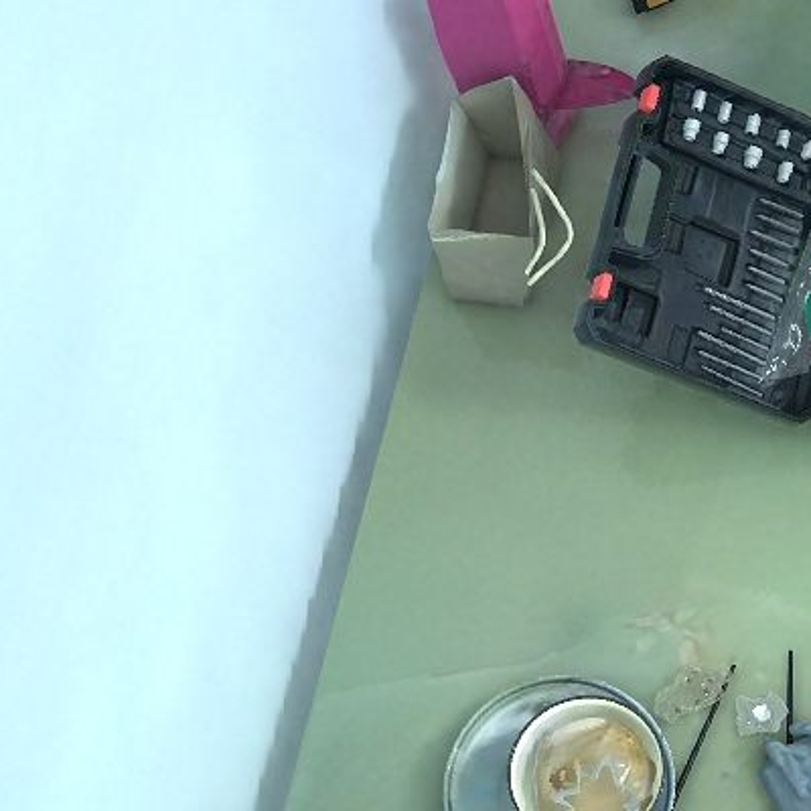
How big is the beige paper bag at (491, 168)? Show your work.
Actual size: about 21.7 cm
Opposite edges: (479, 85), (511, 303)
Size in the image = sqrt((511 - 479)^2 + (303 - 85)^2) = 220 px
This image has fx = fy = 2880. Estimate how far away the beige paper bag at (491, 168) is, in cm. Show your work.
Depth = focal length * actual size / size in the image = 2880 * 21.7 / 220 = 284.1 cm
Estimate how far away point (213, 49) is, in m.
2.309
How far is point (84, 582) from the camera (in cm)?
222.6
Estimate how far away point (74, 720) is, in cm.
225.0
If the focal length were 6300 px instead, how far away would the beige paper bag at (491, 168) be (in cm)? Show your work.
Depth = focal length * actual size / size in the image = 6300 * 21.7 / 220 = 621.4 cm
